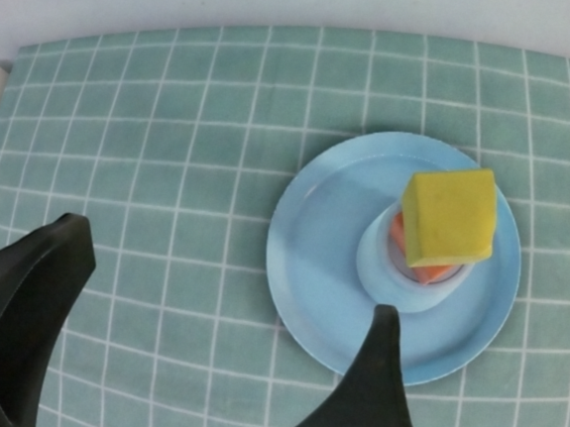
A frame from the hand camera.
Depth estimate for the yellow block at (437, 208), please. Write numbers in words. One hundred forty-nine millimetres.
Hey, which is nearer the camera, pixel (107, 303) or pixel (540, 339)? Pixel (540, 339).
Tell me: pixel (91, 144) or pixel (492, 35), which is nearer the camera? Pixel (492, 35).
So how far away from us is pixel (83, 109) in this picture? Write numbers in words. Three hundred seventy-five millimetres.
